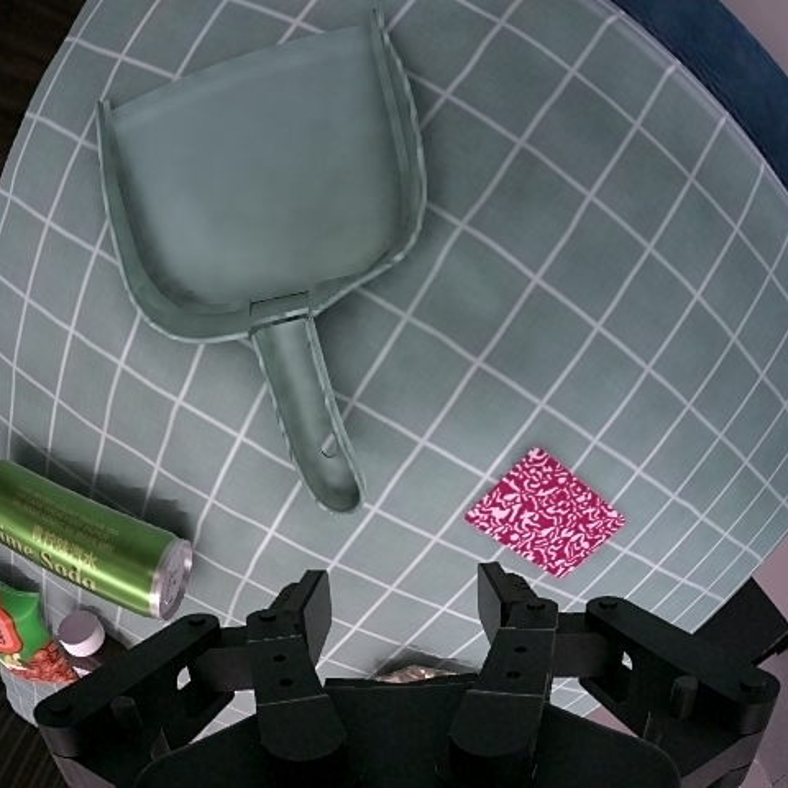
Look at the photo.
pre-approach fingertip alignment for the light green dustpan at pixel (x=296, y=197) (inches):
left 2 / up 6
tip-to-spot at pixel (x=604, y=332) offset (inches):
right 4 / up 4 / forward 2
Tool tip up/down in camera frame to the spot at pixel (x=636, y=201):
up
the card forward separation from fingertips along the gripper's axis (inches):
4
the card lateral side vs the fingertips:
right
end effector advance needed to reach the green drink can (inches):
2
the green drink can L/R of the fingertips:
left
